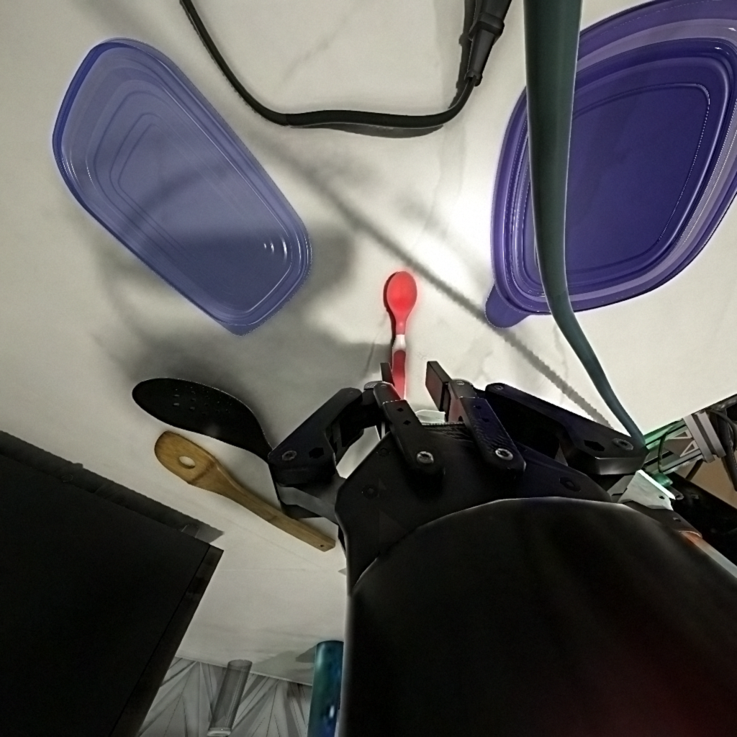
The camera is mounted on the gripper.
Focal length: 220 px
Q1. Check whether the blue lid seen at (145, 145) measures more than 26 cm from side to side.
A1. No

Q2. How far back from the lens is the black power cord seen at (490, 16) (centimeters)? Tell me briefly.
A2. Its depth is about 11.4 cm.

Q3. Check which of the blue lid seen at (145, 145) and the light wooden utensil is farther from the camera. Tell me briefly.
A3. My answer is the light wooden utensil.

